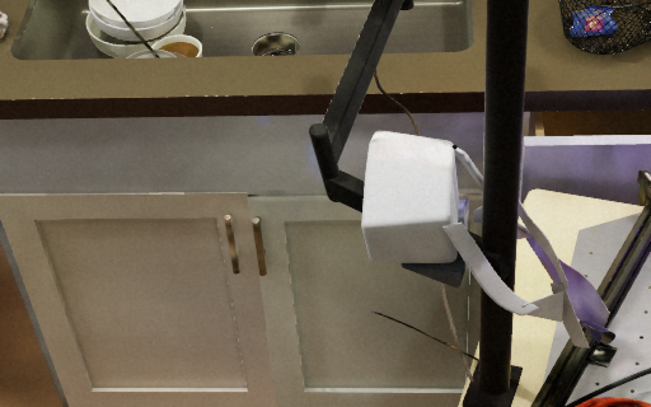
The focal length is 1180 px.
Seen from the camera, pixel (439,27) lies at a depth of 212 centimeters.
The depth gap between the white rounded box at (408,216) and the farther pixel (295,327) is 95 centimeters.
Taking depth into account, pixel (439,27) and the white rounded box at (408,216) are 103 centimeters apart.
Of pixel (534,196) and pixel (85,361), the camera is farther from pixel (85,361).
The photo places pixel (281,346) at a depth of 215 centimeters.
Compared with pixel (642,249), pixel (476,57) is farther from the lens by 28 centimeters.
